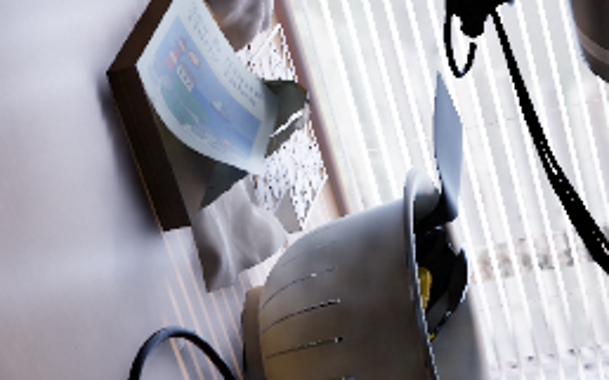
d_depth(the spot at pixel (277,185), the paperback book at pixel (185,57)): 30 centimeters
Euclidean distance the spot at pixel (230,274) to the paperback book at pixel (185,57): 18 centimeters
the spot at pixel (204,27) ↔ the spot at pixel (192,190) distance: 16 centimeters
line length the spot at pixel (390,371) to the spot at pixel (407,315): 4 centimeters
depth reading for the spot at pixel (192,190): 114 centimeters
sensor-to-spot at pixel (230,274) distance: 124 centimeters
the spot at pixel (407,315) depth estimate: 118 centimeters
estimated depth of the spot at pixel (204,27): 123 centimeters
